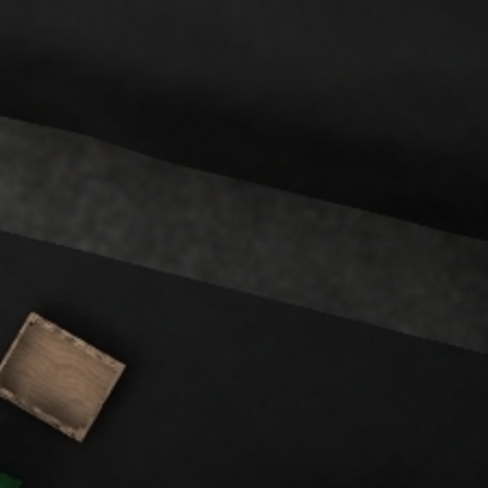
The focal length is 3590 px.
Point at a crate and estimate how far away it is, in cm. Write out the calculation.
Pixel: (57, 361)
Endpoints: (8, 349), (104, 404)
Size in pixels = √((104 - 8)² + (404 - 349)²) = 111 px
Real size ≈ 11.3 cm
Distance = focal length × real size / size in pixels = 3590 × 11.3 / 111 = 365.5 cm
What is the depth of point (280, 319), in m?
3.746
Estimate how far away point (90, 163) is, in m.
4.546
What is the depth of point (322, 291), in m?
4.532
